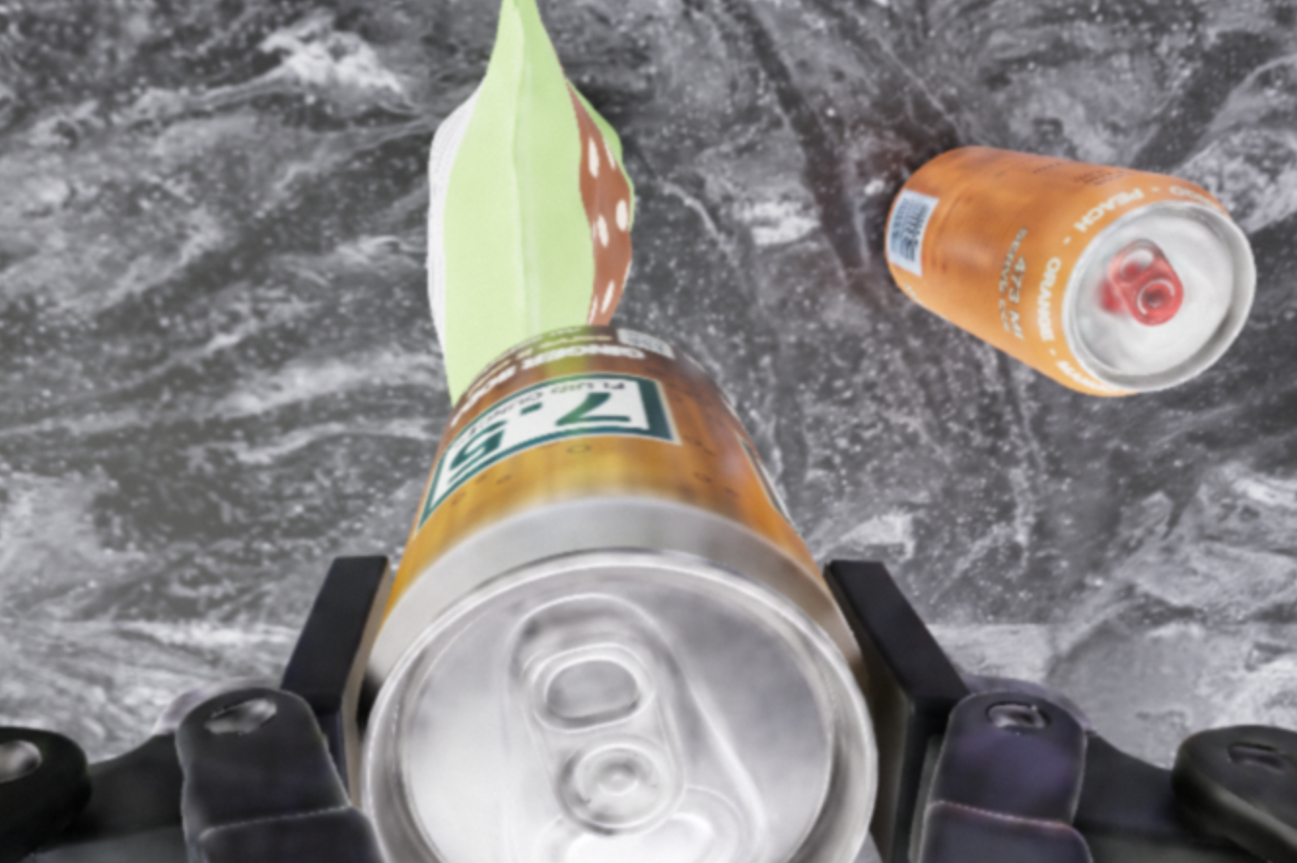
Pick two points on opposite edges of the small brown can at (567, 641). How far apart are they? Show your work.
Real span ~ 5.0 cm
Endpoints: (375, 641), (857, 641)
Span in pixels = 857 - 375 = 482 px
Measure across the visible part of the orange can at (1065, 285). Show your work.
Real span ~ 6.8 cm
Endpoints: (1051, 377), (1085, 163)
Span in pixels = sqrt((1085 - 1051)**2 + (377 - 163)**2) = 217 px
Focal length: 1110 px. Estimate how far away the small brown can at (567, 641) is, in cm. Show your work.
Depth = focal length * real span / span in pixels = 1110 * 5.0 / 482 = 11.5 cm
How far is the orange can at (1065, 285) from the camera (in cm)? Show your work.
Depth = focal length * real span / span in pixels = 1110 * 6.8 / 217 = 34.8 cm
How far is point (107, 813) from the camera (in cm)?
9.9
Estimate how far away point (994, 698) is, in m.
0.105
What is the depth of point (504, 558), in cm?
11.1
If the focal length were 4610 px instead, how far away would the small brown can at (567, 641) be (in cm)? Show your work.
Depth = focal length * real span / span in pixels = 4610 * 5.0 / 482 = 47.8 cm
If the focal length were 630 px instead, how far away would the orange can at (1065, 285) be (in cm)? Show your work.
Depth = focal length * real span / span in pixels = 630 * 6.8 / 217 = 19.7 cm
